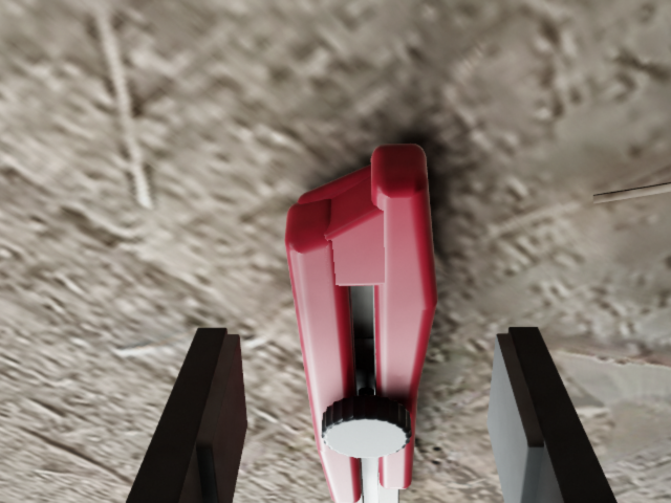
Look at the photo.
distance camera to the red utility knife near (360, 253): 6.3 in
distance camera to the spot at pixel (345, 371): 7.6 in
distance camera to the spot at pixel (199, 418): 5.6 in
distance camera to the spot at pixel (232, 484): 6.3 in
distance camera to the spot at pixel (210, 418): 5.6 in
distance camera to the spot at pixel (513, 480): 5.9 in
